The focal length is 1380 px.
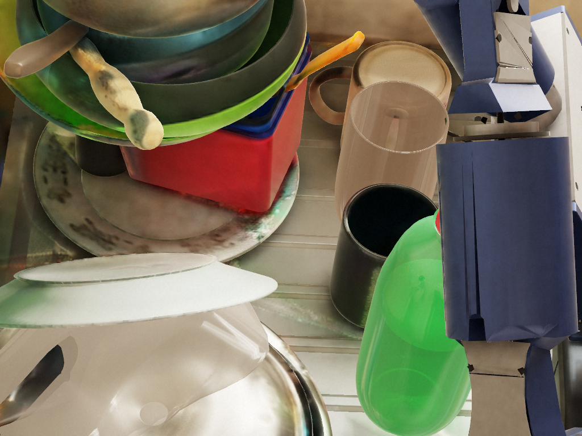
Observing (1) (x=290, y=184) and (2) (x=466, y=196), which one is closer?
(2) (x=466, y=196)

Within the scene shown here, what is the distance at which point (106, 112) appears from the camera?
0.979 metres

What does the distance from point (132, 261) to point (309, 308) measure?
168 mm

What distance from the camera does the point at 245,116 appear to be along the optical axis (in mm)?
1047

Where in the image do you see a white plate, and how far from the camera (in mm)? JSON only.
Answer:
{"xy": [93, 298], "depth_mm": 917}

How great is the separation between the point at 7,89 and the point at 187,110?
1.059 ft

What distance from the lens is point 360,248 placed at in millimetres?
1039

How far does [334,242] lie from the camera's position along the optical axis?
116.2 cm

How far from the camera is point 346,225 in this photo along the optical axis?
1050mm

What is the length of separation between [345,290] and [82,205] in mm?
239

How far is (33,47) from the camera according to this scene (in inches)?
34.77

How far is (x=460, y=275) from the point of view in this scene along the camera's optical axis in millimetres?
607

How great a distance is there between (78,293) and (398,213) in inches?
11.65

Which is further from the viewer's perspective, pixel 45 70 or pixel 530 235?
pixel 45 70

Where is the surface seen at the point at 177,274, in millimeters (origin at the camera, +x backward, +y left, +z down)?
(-950, 78, 39)

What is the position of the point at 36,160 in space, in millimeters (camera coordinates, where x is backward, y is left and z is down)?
(-1168, 216, -48)

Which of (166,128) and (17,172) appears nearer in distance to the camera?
(166,128)

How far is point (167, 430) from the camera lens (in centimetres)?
89.3
